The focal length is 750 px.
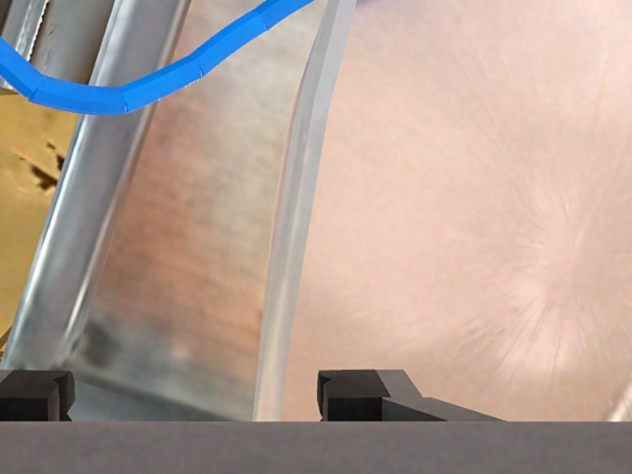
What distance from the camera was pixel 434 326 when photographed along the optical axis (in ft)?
1.099

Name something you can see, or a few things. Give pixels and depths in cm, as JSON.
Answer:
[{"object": "blue hose", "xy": [8, 58], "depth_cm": 25.8}]

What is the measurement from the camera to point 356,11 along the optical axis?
0.311 metres

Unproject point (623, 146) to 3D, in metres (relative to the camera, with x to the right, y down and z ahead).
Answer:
(0.131, -0.039, 0.333)

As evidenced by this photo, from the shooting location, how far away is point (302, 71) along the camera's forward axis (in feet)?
1.282

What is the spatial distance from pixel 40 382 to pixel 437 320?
0.238 meters

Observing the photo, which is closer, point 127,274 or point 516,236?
point 516,236

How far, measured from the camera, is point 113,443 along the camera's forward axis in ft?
0.234

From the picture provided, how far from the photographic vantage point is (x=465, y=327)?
1.105 feet

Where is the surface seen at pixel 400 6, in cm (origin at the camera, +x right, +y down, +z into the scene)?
(3.5, -9.6, 31.3)

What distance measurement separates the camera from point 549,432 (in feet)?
0.254

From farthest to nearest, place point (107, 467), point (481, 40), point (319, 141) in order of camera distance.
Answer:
1. point (481, 40)
2. point (319, 141)
3. point (107, 467)

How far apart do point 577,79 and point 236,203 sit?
0.175 metres

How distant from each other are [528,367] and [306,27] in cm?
19.8

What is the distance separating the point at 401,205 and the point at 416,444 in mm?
255

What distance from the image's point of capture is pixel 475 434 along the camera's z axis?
0.250ft

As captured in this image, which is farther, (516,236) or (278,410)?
(516,236)

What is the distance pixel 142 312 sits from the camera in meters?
0.399
